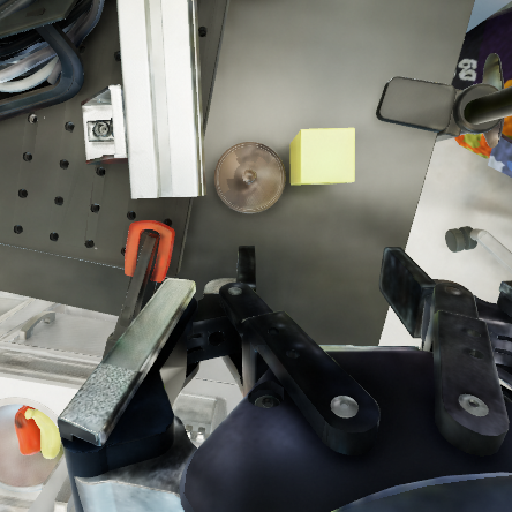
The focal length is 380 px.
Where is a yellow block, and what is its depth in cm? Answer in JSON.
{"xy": [314, 164], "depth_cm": 20.8}
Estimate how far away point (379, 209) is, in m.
0.271
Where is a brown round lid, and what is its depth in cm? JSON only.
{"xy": [263, 177], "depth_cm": 25.9}
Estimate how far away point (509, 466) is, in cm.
7.0
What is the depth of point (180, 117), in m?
0.215
